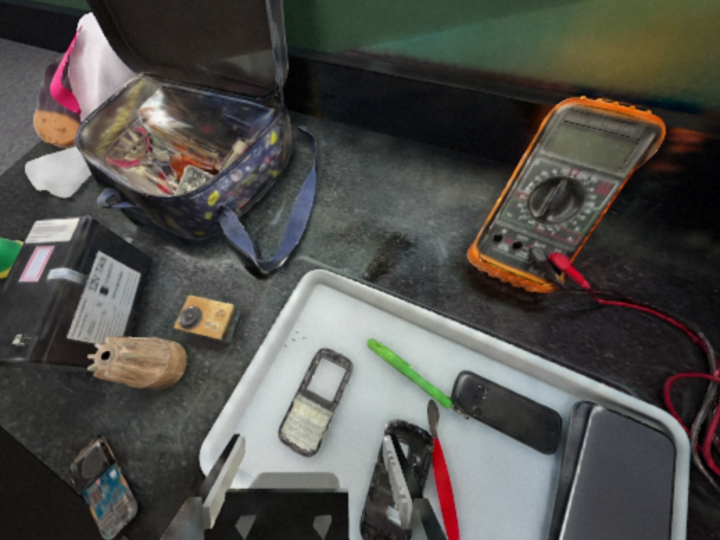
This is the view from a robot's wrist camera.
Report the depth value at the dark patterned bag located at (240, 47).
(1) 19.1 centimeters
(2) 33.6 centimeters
(2)
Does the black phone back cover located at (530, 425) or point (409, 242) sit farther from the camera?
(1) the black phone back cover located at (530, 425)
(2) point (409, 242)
(2)
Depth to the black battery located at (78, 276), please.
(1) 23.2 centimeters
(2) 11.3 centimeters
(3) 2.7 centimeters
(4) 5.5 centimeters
(1)
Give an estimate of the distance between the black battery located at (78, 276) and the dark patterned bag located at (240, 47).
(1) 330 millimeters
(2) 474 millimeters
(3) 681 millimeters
(1)
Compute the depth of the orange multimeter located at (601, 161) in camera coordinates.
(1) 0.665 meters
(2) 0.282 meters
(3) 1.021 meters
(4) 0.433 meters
(2)
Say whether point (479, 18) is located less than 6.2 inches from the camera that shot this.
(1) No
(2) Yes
(1)
